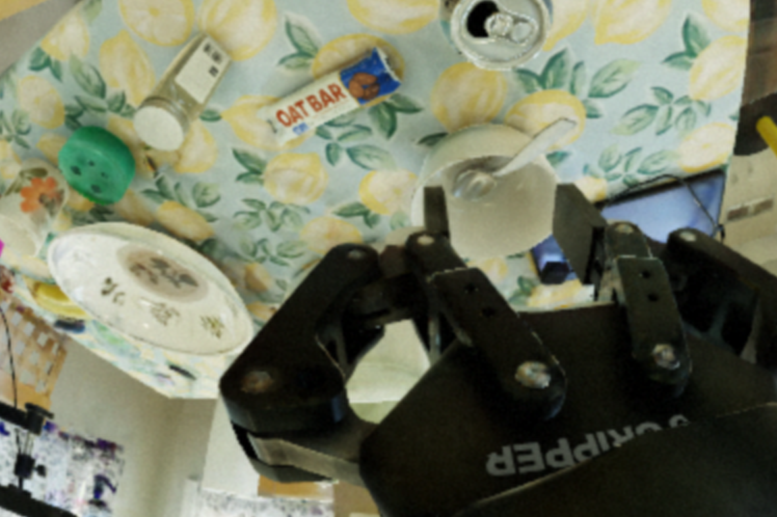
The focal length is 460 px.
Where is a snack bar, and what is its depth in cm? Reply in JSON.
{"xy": [343, 88], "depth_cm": 38.4}
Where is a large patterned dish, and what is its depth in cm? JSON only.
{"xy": [171, 283], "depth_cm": 61.9}
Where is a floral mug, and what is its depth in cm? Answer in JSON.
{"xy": [46, 196], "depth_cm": 43.5}
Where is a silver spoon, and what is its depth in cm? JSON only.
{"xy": [466, 183], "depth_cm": 47.8}
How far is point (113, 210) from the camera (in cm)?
51.7
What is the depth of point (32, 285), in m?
0.64
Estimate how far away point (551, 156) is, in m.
0.47
